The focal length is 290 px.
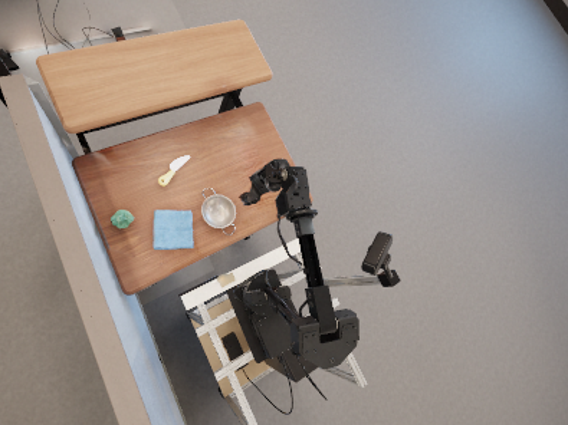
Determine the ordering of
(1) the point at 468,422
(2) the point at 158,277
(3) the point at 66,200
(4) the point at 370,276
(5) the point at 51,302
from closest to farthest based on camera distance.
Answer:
(3) the point at 66,200 < (4) the point at 370,276 < (2) the point at 158,277 < (5) the point at 51,302 < (1) the point at 468,422

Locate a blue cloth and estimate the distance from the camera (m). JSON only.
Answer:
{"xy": [174, 229], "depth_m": 0.758}

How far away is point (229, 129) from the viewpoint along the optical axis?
912mm

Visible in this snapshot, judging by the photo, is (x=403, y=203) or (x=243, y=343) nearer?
(x=243, y=343)

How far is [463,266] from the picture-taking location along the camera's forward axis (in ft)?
6.639

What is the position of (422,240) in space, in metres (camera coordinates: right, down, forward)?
(0.801, 0.165, 1.944)

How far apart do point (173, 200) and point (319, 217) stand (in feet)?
3.389

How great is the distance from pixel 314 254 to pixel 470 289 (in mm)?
1886

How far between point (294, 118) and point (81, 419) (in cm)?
177.2

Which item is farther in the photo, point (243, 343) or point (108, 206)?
point (243, 343)

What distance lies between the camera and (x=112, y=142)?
4.315 feet

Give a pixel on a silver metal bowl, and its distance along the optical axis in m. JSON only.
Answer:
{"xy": [220, 210], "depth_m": 0.833}

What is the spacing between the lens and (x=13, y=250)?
41.12 inches

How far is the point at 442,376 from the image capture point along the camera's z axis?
1744 mm

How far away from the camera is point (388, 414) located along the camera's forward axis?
1.558m

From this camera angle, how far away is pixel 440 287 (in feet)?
6.247

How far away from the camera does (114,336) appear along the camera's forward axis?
470 millimetres

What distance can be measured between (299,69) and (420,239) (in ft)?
4.258

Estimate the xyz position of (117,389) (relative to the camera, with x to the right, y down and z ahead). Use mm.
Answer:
(-283, 296, 454)
